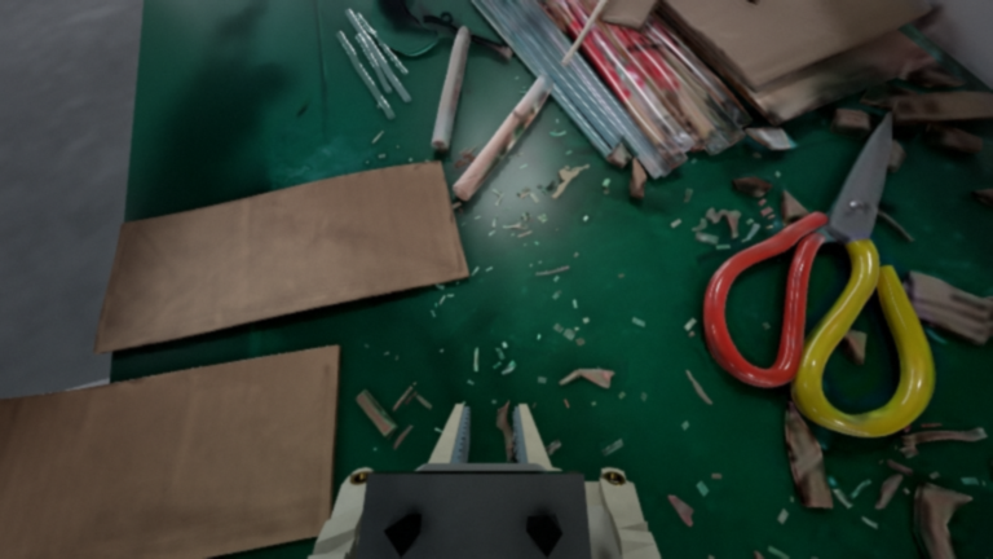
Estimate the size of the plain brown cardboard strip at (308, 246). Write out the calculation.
Physical size ≈ 22.7 cm
Opposite edges: (106, 289), (454, 216)
Size in the image = √((454 − 106)² + (289 − 216)²) = 356 px
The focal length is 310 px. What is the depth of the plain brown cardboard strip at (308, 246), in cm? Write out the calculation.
Depth = focal length × physical size / size in the image = 310 × 22.7 / 356 = 19.8 cm
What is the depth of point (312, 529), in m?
0.153
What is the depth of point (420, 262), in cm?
19.9
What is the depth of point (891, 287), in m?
0.183
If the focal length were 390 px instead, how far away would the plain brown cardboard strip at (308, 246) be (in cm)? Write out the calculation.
Depth = focal length × physical size / size in the image = 390 × 22.7 / 356 = 24.9 cm
